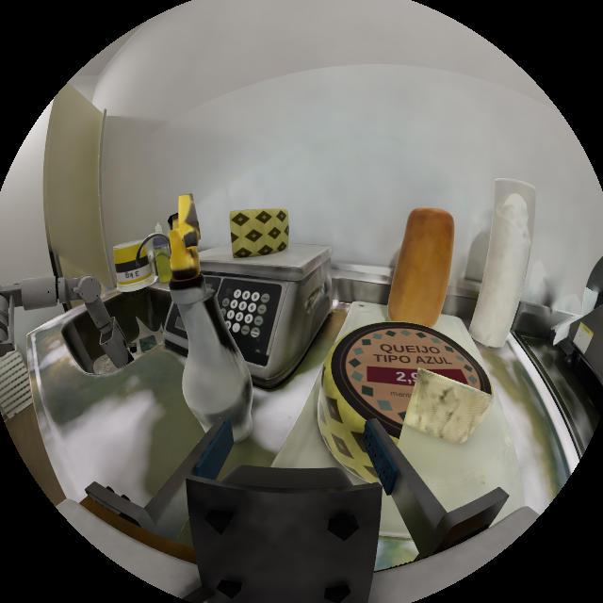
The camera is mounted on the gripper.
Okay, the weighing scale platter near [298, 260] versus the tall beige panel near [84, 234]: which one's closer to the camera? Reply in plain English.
Pretty sure it's the weighing scale platter.
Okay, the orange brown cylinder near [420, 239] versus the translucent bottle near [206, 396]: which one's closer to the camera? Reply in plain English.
Pretty sure it's the translucent bottle.
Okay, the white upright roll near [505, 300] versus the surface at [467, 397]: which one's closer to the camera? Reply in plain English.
Pretty sure it's the surface at [467, 397].
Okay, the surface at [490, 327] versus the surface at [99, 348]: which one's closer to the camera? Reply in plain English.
Pretty sure it's the surface at [490, 327].
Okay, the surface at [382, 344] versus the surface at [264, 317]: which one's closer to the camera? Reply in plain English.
Pretty sure it's the surface at [382, 344].
